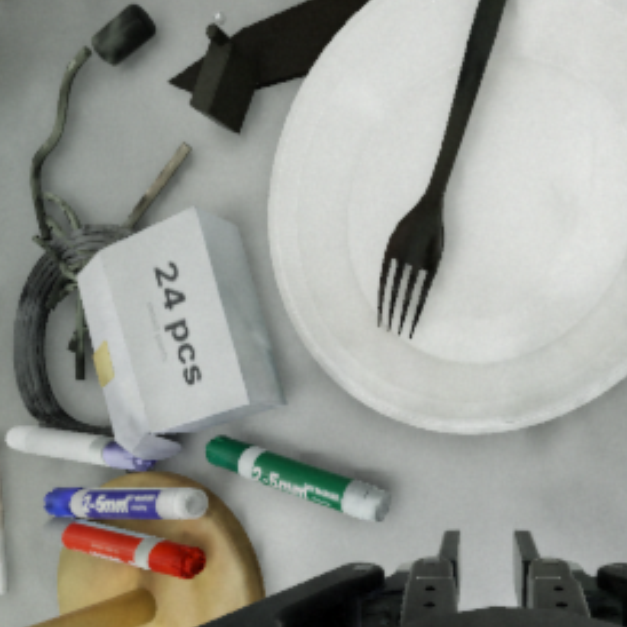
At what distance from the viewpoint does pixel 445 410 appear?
0.788 ft

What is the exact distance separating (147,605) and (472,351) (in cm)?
25.9

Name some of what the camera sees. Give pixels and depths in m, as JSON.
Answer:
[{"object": "green marker", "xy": [314, 479], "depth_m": 0.284}, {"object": "blue marker", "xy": [172, 506], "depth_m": 0.317}, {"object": "black plastic fork", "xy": [413, 243], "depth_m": 0.269}, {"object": "white box", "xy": [223, 367], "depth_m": 0.313}]

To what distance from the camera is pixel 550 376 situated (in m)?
0.217

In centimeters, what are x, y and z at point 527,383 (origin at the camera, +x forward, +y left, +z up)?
(22.4, -10.2, -3.2)

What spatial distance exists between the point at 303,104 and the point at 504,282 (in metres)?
0.143

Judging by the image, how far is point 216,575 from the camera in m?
0.317

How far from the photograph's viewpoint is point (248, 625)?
0.345ft

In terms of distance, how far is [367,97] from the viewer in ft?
1.014

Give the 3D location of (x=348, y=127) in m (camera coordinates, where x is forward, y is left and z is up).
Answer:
(0.314, -0.028, 0.096)

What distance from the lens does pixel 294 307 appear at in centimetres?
30.0

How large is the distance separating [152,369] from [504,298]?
0.687ft

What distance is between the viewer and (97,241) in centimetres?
42.2

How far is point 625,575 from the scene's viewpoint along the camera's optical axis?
0.344 feet
